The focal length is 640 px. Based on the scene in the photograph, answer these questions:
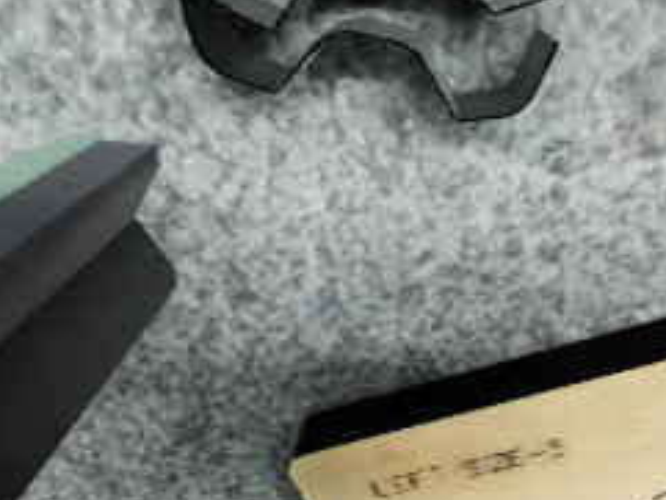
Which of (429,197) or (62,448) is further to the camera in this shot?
(62,448)

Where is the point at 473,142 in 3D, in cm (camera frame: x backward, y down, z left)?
(-14.2, -2.4, -3.3)

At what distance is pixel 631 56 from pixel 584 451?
0.310 ft

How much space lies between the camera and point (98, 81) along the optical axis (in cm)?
15.0

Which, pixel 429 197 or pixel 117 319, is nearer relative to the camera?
pixel 117 319

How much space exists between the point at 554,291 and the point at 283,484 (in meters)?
0.10

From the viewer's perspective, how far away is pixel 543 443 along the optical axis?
0.15m

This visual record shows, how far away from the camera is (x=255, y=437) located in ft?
0.61

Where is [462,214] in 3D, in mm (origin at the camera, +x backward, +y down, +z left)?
(-150, -8, -32)

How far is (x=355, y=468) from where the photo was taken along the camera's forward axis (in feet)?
0.54

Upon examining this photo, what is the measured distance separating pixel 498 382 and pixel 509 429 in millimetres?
12

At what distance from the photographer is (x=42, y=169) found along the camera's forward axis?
0.260 ft

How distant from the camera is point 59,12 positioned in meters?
0.14

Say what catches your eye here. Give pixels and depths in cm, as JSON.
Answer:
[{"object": "bent black strip", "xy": [526, 81], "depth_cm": 12.1}]

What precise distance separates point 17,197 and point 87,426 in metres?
0.14

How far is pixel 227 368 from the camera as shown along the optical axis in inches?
6.99

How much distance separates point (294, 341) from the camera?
0.561ft
